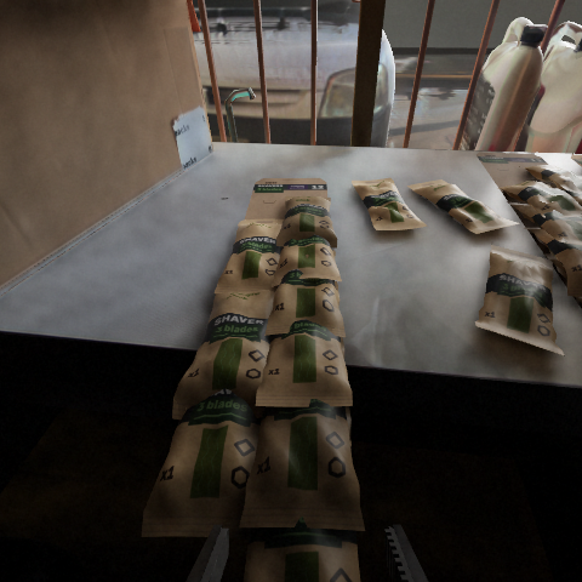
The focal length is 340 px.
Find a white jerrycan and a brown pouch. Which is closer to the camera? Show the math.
White jerrycan: at (515, 61), depth ~ 60.0 cm
Brown pouch: at (323, 485), depth ~ 18.6 cm
Depths: 18.6 < 60.0
Closer to the camera: brown pouch
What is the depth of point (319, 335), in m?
0.262
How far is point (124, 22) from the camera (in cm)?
40.9
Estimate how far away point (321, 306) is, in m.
0.281
